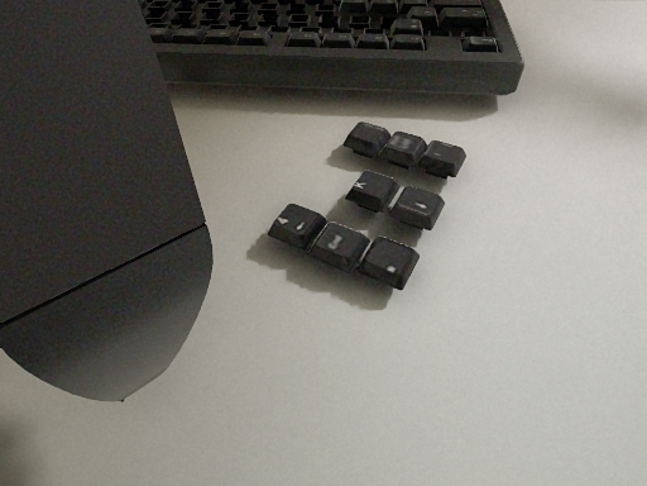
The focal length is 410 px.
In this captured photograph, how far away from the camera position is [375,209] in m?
0.16

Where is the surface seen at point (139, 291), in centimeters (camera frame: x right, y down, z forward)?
(-2.4, 0.6, 5.3)

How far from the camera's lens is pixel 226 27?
245mm

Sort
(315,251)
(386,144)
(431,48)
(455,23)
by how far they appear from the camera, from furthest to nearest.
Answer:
(455,23) → (431,48) → (386,144) → (315,251)

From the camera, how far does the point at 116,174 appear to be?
4.6 cm

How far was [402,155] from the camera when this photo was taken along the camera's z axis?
7.01 inches

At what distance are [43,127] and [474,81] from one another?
21.0cm

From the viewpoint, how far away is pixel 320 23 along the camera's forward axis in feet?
0.81

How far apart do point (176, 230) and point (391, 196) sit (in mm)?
122

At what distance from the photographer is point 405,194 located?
0.526ft

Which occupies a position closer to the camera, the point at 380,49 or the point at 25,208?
the point at 25,208

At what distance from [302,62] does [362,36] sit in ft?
0.12

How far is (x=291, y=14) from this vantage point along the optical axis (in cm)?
25.6

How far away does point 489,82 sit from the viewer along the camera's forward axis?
0.679 feet

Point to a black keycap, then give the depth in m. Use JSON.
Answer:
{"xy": [300, 224], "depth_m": 0.151}

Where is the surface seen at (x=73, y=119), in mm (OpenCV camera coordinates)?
(-25, -12, 41)

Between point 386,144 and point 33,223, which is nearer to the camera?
point 33,223

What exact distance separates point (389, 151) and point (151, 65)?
5.73 inches
